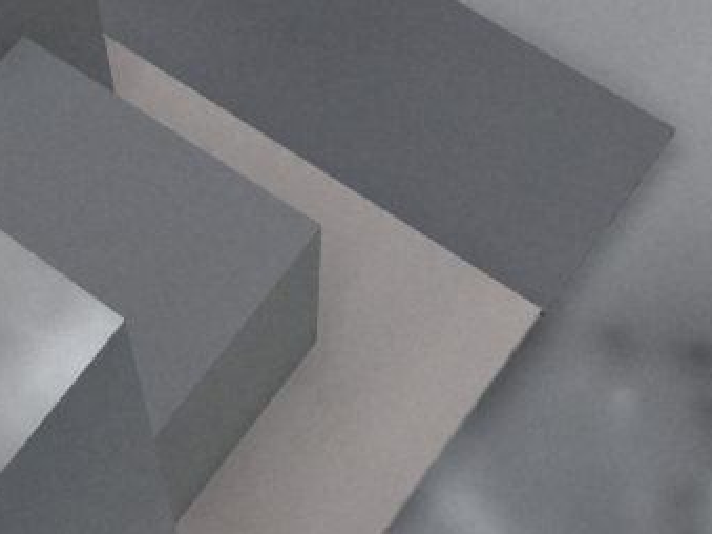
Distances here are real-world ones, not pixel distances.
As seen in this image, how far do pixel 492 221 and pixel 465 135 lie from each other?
2.8cm

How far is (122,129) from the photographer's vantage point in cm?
34.8

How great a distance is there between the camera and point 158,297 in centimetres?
33.0

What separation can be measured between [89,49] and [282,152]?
0.062 m

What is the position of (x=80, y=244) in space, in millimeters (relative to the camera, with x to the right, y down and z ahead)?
(-61, -5, 335)

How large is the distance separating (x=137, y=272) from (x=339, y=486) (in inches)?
3.33

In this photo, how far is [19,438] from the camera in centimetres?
16.9

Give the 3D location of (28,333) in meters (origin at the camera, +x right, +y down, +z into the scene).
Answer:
(-0.038, 0.008, 0.174)

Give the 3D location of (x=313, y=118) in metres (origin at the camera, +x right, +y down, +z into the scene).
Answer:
(-0.012, -0.041, 0.432)

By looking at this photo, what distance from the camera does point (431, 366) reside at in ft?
1.300

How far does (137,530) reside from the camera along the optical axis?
23.2cm

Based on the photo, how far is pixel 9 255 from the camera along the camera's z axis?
0.179 meters

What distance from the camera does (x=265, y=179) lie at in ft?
1.373

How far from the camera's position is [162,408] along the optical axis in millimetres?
319

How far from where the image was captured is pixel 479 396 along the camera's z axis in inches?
15.56
